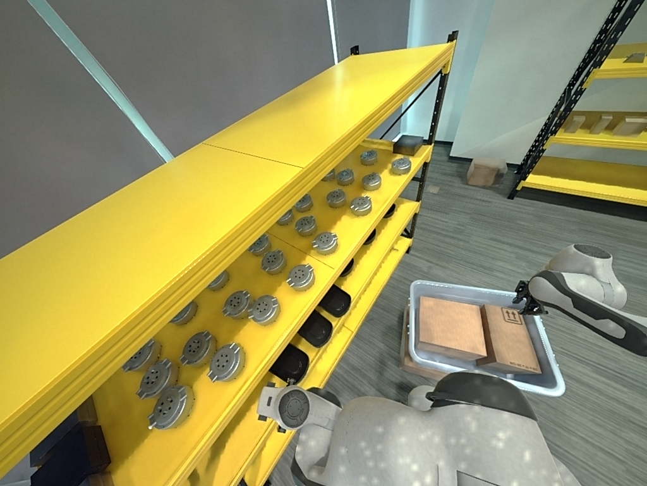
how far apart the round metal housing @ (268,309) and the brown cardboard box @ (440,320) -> approximately 98.0cm
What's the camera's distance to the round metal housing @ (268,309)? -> approximately 65.2cm
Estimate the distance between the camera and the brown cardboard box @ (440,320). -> approximately 112.2cm
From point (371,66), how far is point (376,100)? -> approximately 40.1cm
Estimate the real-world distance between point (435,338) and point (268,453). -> approximately 108.4cm
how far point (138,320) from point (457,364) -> approximately 147.5cm
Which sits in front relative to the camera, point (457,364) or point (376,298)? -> point (457,364)
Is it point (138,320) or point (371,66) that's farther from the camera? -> point (371,66)
